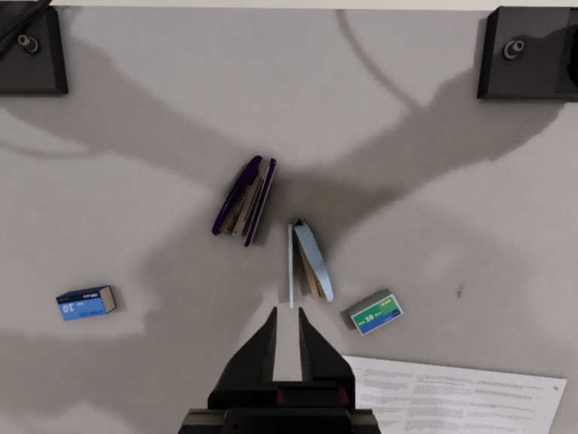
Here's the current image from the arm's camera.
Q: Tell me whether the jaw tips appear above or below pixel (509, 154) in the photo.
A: Below
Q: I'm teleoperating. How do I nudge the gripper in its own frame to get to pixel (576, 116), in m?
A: 0.297 m to the right; 0.197 m up; 0.024 m forward
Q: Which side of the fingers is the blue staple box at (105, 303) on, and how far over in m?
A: 0.205 m to the left
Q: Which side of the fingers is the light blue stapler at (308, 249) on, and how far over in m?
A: 0.020 m to the right
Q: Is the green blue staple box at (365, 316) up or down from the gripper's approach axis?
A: Down
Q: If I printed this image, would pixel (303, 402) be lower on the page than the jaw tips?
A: Yes
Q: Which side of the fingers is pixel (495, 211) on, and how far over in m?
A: 0.228 m to the right
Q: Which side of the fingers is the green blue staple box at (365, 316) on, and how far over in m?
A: 0.086 m to the right
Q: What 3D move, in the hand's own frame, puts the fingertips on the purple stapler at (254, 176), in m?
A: 0.034 m to the left; 0.133 m up; 0.018 m forward
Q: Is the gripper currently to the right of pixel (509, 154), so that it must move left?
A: No
